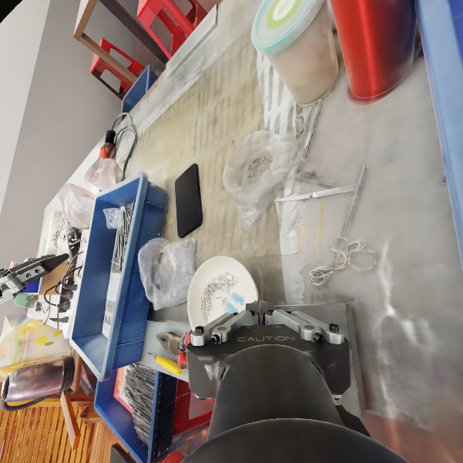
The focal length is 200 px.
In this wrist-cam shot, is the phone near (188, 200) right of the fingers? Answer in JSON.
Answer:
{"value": false}
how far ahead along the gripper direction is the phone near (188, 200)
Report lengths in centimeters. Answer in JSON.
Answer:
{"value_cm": 20.4}
